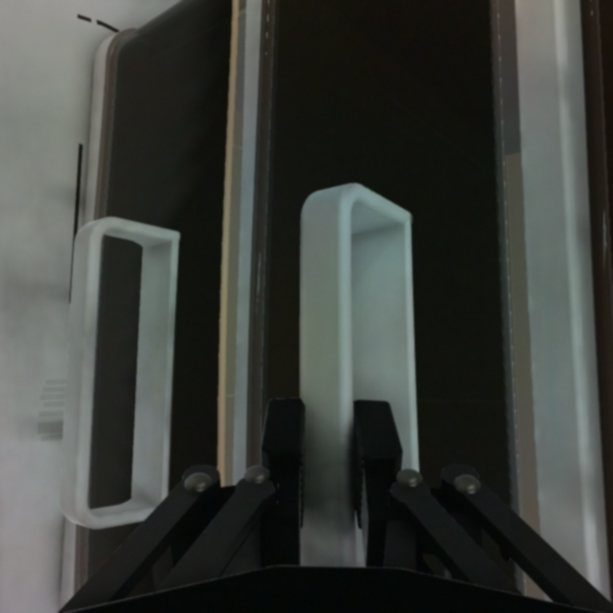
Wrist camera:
Looking through the camera, point (274, 528) is about 4.1 inches away.
For point (464, 504) versus point (595, 599), the deeper object is point (464, 504).
When point (402, 397) and point (287, 413) are compared by distance to the camera, the closer is point (287, 413).
From where the picture was taken, point (565, 173) is about 5.5 inches away.
The z-distance from the camera to point (568, 128) is 5.7 inches.
